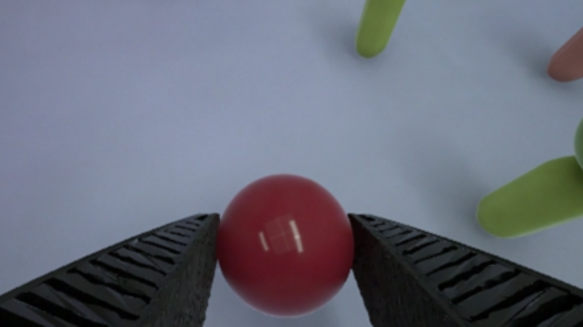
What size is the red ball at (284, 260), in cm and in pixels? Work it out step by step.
Actual span ≈ 3.2 cm
Edges: (284, 173), (284, 317)
Span in pixels = 317 − 173 = 144 px
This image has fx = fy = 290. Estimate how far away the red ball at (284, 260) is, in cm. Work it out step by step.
Depth = focal length × actual span / span in pixels = 290 × 3.2 / 144 = 6.4 cm
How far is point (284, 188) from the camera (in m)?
0.066
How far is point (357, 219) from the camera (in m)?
0.072
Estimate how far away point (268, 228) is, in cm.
6.0
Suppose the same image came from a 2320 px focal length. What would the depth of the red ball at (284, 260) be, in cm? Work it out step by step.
Depth = focal length × actual span / span in pixels = 2320 × 3.2 / 144 = 51.6 cm
